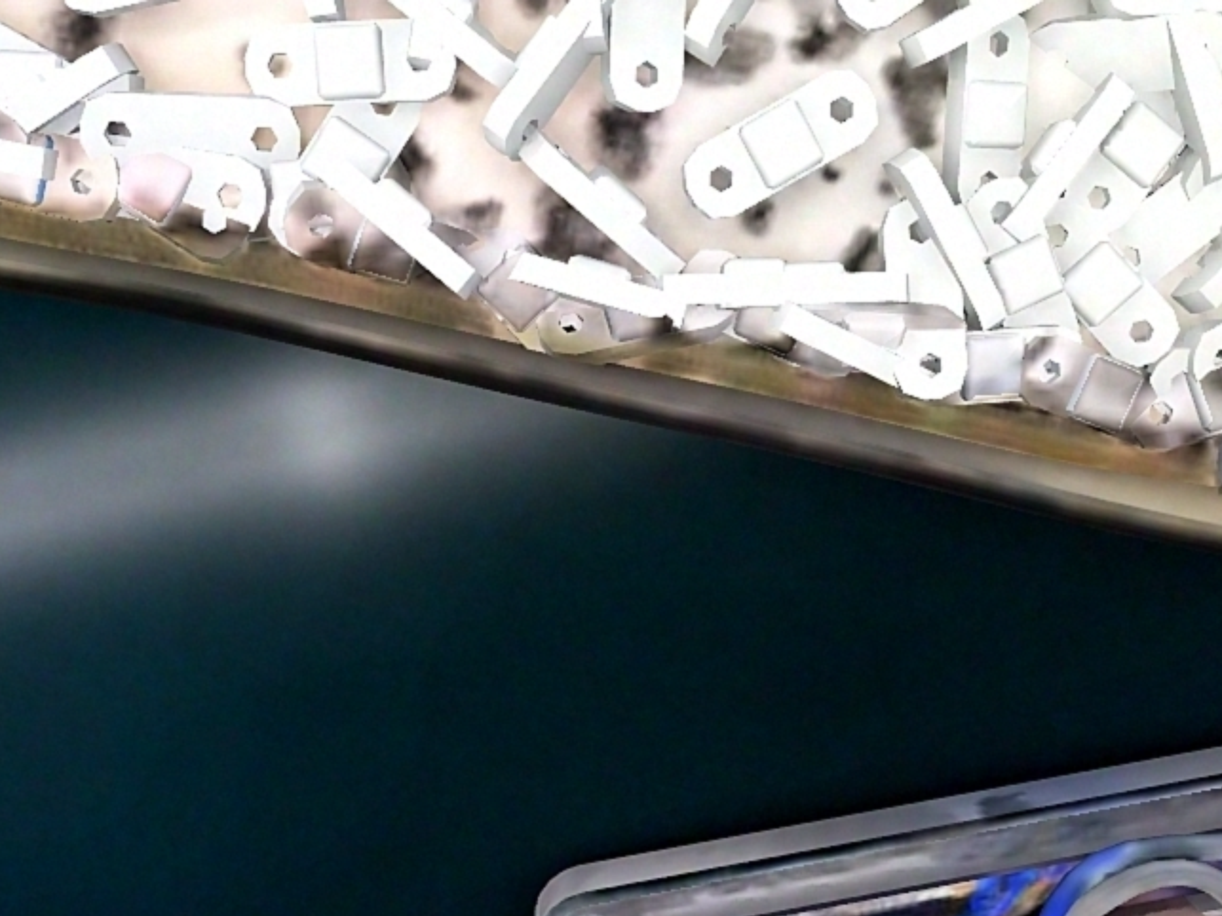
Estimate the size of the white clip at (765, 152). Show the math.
True span ~ 2.1 cm
Edge pixels: (688, 197), (872, 92)
Span in pixels = sqrt((872 - 688)**2 + (197 - 92)**2) = 212 px
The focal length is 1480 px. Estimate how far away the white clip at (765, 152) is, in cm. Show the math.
Distance = focal length * true span / span in pixels = 1480 * 2.1 / 212 = 14.7 cm
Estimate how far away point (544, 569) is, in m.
0.182
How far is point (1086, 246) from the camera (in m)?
0.157
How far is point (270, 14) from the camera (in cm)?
14.7
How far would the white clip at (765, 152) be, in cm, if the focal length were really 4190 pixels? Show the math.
Distance = focal length * true span / span in pixels = 4190 * 2.1 / 212 = 41.5 cm
